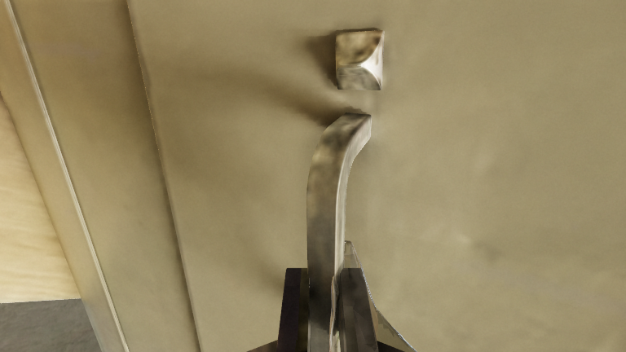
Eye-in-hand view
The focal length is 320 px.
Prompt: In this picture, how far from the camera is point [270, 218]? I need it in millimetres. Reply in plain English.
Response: Close to 132 millimeters.

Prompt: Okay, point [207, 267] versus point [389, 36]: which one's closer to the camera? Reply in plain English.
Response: Point [389, 36], by the look of it.

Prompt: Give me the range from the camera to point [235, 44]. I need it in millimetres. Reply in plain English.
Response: 108 millimeters.

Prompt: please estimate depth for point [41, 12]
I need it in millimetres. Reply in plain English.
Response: The camera is 149 millimeters from point [41, 12].

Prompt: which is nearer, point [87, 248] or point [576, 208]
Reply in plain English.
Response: Point [576, 208].

